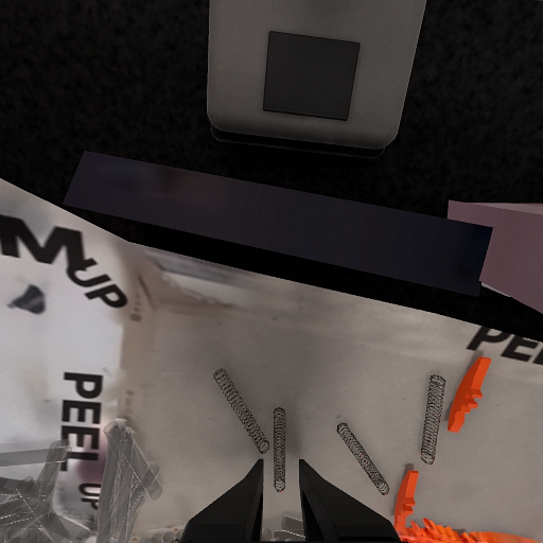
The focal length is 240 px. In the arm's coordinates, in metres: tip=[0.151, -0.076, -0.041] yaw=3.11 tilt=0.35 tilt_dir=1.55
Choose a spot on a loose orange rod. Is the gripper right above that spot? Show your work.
Loose orange rod: at (403, 504)
Spot straight below the gripper: (280, 458)
Offset right in the picture ≈ 0.078 m
Offset up in the picture ≈ -0.032 m
Picture right, in the arm's axes = (cos(yaw), sin(yaw)) = (cos(3.11), sin(3.11)) = (-1.000, 0.032)
Picture up, in the arm's axes = (-sin(yaw), cos(yaw)) = (-0.032, -1.000)
Move = offset right × picture right + offset up × picture up = 0.078 × (-1.000, 0.032) + (-0.032) × (-0.032, -1.000) = (-0.077, 0.034) m
New position = tip + move = (0.151, -0.076) + (-0.077, 0.034) = (0.074, -0.042) m
Length of the move = √((-0.077)² + 0.034²) = 0.084 m
Lined up (within 0.02 m)? 0.084 ≥ 0.02, so no
